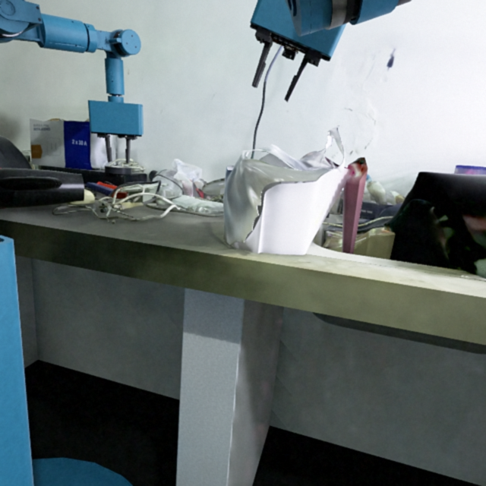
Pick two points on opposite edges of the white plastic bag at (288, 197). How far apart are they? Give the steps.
True size ~ 20.0 cm
Endpoints: (224, 215), (345, 183)
Size in the image = sqrt((345 - 224)**2 + (215 - 183)**2) = 125 px
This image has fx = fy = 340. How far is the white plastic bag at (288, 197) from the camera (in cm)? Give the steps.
Depth = focal length * true size / size in the image = 340 * 20.0 / 125 = 54.4 cm
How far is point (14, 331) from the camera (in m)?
0.386
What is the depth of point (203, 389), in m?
0.633
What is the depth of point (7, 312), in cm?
37.5
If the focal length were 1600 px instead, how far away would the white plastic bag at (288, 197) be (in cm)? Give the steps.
Depth = focal length * true size / size in the image = 1600 * 20.0 / 125 = 256.0 cm
